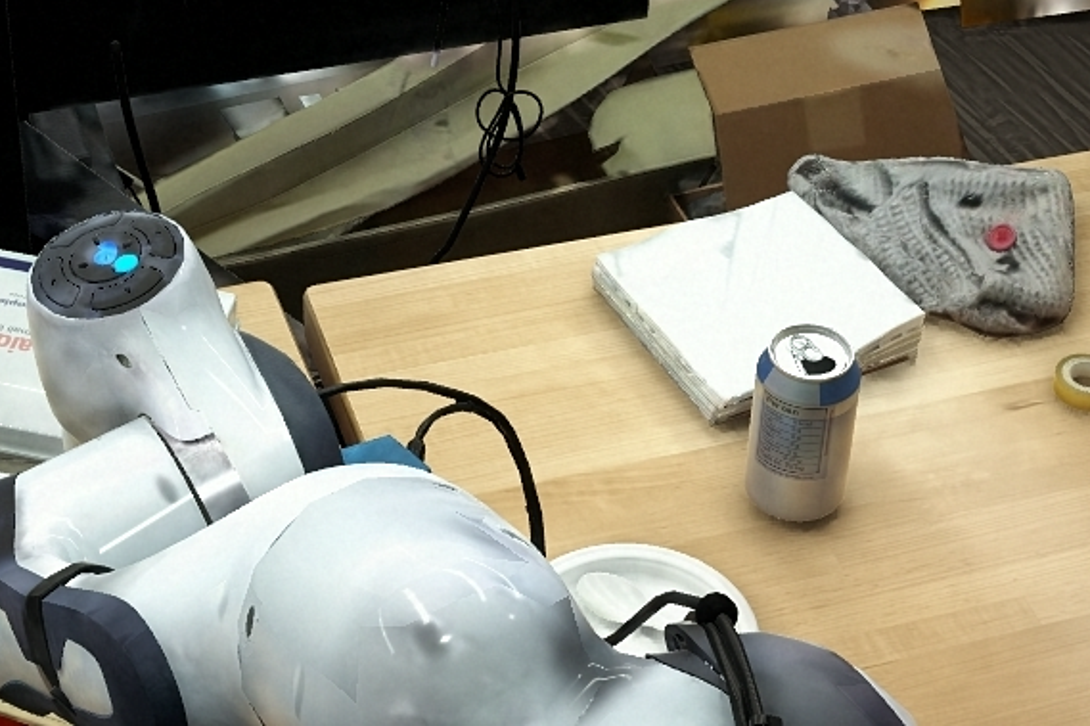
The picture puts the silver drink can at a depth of 6 ft.
